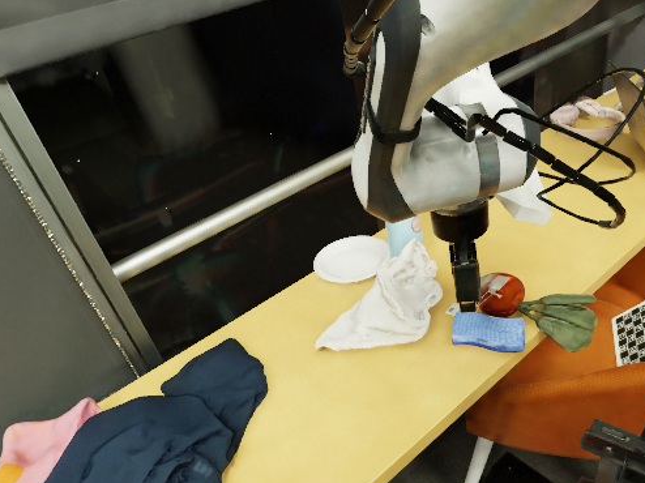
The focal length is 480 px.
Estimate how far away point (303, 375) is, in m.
0.804
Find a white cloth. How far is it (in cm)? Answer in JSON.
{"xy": [405, 316], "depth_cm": 79.5}
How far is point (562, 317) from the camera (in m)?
0.766
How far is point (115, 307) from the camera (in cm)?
86.2
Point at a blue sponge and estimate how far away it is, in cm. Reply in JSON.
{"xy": [481, 334], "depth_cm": 76.7}
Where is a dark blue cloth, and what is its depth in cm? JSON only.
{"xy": [123, 452], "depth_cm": 66.0}
